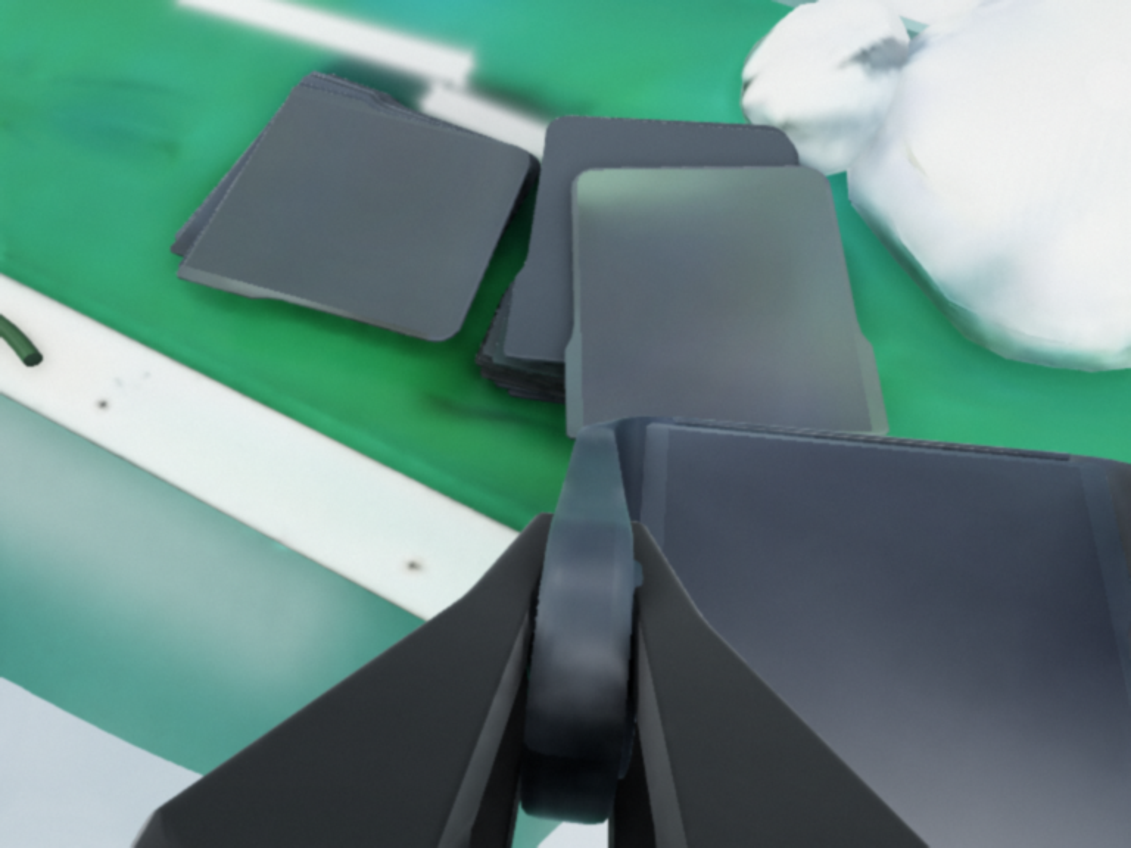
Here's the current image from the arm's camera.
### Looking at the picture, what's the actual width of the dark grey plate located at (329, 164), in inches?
5.7 inches

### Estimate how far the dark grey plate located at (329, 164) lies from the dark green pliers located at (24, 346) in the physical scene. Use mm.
176 millimeters

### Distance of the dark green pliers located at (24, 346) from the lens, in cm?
37.0 centimeters

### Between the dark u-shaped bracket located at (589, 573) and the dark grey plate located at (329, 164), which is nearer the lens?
The dark u-shaped bracket

